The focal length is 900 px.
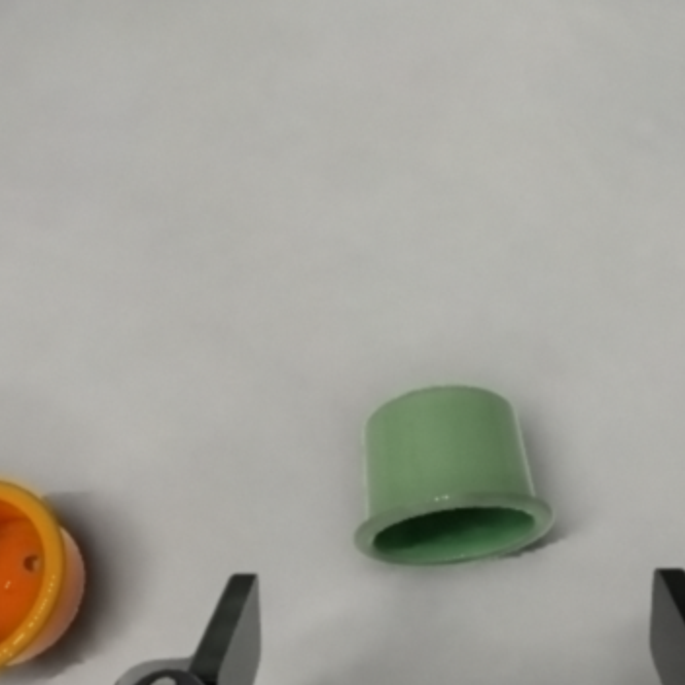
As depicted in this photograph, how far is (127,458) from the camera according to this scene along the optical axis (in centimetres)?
29.0

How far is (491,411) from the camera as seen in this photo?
24.2 cm

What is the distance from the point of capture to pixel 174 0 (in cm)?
35.5

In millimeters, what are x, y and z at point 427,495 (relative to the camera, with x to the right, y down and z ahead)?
(22, 38, 228)

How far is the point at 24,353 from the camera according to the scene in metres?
0.306

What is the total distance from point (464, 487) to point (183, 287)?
0.427ft

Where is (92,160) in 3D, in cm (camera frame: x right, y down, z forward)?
(-8.9, -6.6, 33.1)

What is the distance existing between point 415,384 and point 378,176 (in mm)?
79

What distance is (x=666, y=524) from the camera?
0.268 meters

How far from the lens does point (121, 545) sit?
0.921 ft

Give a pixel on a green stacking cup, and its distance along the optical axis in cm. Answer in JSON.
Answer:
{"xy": [471, 477], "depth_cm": 22.9}

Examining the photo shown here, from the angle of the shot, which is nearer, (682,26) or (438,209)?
(438,209)

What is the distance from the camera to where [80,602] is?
27.6 centimetres

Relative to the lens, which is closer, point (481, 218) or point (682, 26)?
point (481, 218)

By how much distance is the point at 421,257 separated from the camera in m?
0.306

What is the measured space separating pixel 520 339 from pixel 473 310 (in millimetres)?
18

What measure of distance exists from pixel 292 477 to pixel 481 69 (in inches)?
6.61
